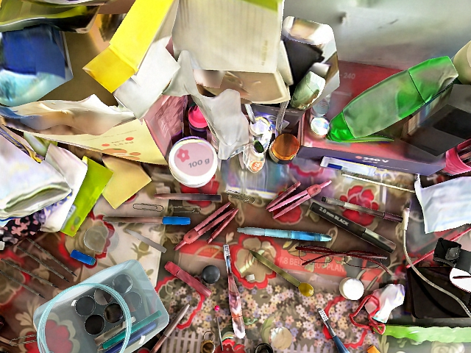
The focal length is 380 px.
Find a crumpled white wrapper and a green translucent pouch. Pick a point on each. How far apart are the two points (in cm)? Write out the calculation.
Crumpled white wrapper: at (396, 291), depth ≈ 54.3 cm
Green translucent pouch: at (414, 81), depth ≈ 46.5 cm
Difference across the image ≈ 28.3 cm
Depth difference = 54.3 − 46.5 = 7.8 cm
Distance = √(difference across the image² + depth difference²) = √(28.3² + 7.8²) = 29.4 cm
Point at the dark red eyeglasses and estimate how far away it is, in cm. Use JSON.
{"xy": [364, 258], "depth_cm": 52.6}
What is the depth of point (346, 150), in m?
0.550
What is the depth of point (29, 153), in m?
0.445
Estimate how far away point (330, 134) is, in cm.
53.9
